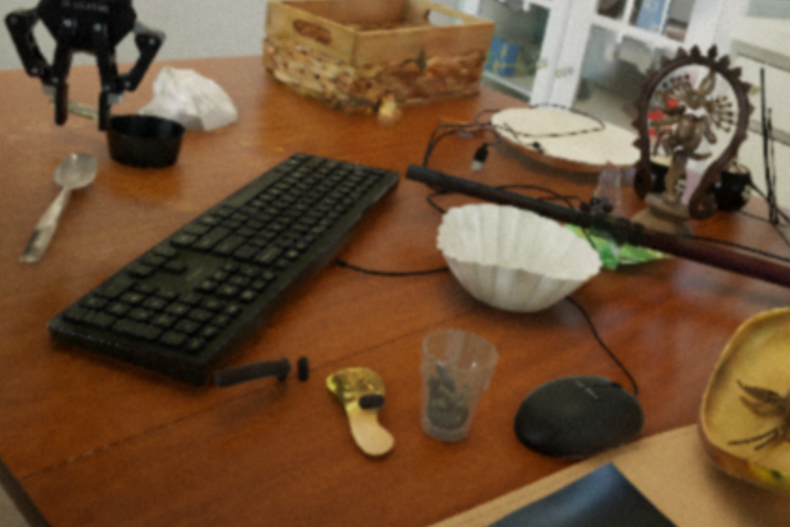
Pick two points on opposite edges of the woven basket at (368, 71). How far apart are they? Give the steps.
Real span ≈ 35.1 cm
Opposite edges: (261, 55), (485, 55)
Apparent span = 485 - 261 = 224 px
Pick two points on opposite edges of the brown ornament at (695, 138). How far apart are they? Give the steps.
Real span ≈ 11.8 cm
Opposite edges: (639, 133), (743, 143)
Apparent span = √((743 - 639)² + (143 - 133)²) = 104 px
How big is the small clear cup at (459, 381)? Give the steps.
Real span ≈ 7.6 cm
Opposite edges: (459, 328), (459, 440)
Apparent span = 440 - 328 = 112 px
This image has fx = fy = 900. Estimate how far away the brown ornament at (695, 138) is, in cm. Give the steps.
Depth = focal length × real span / apparent span = 900 × 11.8 / 104 = 102.1 cm
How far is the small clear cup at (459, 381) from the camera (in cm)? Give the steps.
Depth = focal length × real span / apparent span = 900 × 7.6 / 112 = 61.1 cm
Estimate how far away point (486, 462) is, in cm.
60.9
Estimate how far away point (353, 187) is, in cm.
96.0
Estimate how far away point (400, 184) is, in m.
1.06
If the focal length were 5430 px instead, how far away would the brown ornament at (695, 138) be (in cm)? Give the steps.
Depth = focal length × real span / apparent span = 5430 × 11.8 / 104 = 616.1 cm
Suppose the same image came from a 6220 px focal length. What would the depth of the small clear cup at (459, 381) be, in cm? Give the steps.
Depth = focal length × real span / apparent span = 6220 × 7.6 / 112 = 422.1 cm
